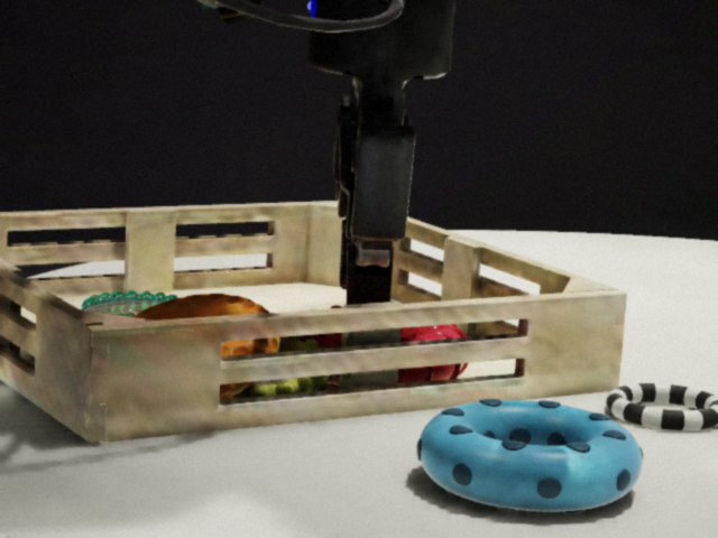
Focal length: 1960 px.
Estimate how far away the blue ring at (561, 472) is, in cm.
84.1
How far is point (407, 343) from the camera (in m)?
0.965
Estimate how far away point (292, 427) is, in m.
0.929
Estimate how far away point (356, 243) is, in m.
1.006
